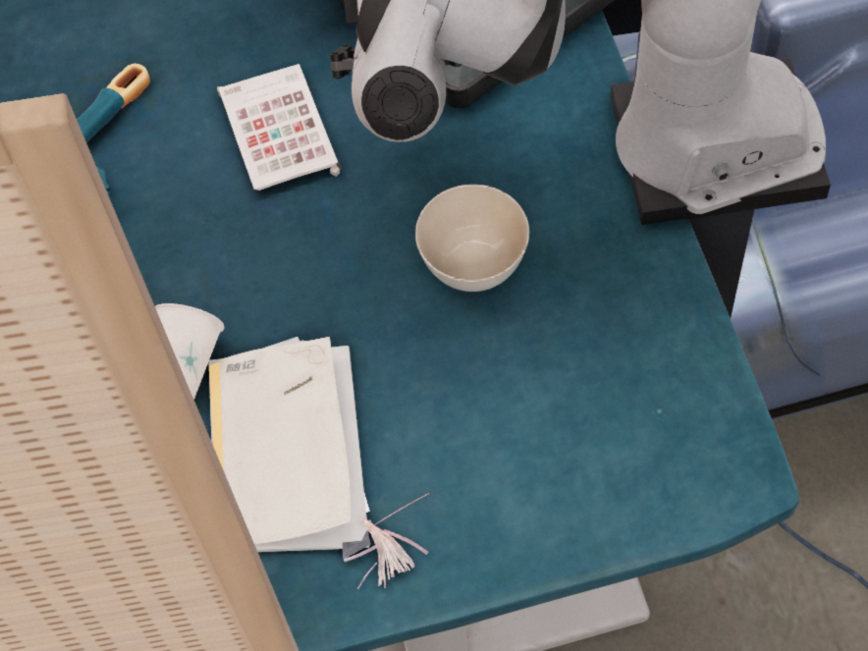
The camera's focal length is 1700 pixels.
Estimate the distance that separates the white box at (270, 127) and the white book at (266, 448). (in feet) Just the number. 1.3
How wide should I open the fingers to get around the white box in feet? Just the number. 0.3
